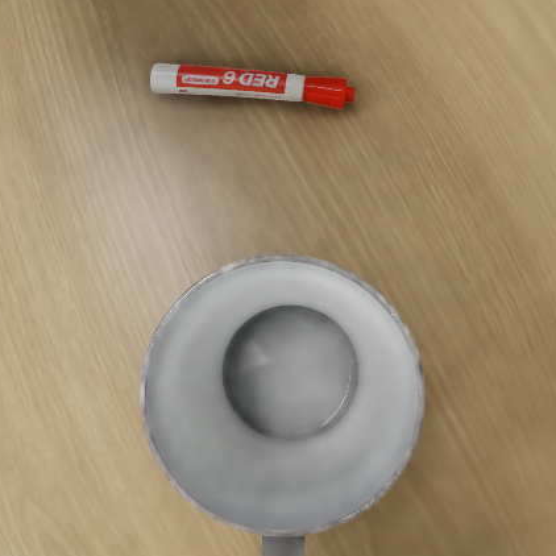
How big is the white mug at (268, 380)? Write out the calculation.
Actual size ≈ 9.0 cm
Edges: (189, 287), (374, 503)
Apparent size = sqrt((374 - 189)^2 + (503 - 287)^2) = 284 px
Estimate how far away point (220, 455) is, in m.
0.199
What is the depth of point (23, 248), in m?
0.282
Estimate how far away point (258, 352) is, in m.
0.266
